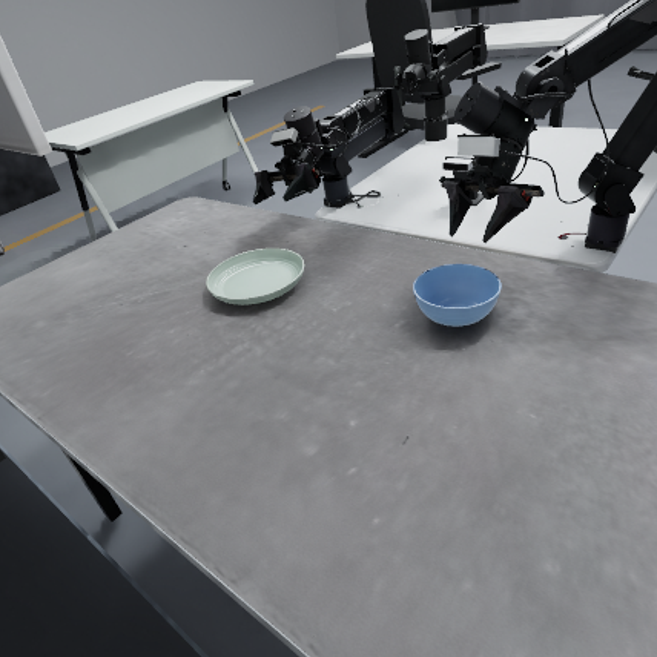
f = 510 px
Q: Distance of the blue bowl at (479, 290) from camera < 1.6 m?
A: yes
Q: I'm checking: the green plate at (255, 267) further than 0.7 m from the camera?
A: yes
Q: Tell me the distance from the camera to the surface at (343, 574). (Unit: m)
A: 0.512 m
